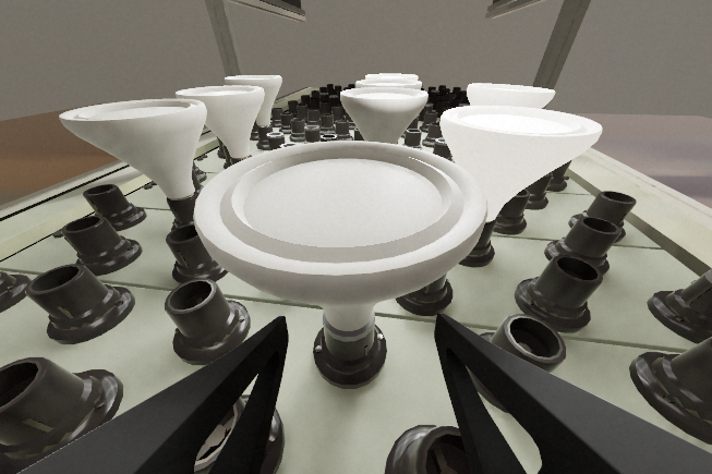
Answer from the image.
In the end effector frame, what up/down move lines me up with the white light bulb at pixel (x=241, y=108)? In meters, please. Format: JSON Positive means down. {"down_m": -0.112}
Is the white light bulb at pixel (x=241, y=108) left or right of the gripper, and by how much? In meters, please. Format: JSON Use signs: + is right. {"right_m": -0.163}
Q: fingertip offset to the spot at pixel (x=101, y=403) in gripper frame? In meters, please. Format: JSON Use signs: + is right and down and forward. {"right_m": -0.171, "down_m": 0.083, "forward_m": 0.019}
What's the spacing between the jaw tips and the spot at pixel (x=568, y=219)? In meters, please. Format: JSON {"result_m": 0.401}
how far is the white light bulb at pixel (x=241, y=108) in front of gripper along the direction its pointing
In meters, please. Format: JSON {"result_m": 0.312}
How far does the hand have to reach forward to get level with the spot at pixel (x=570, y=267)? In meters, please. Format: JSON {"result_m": 0.104}
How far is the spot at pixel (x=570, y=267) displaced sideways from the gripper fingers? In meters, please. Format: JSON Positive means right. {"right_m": 0.193}
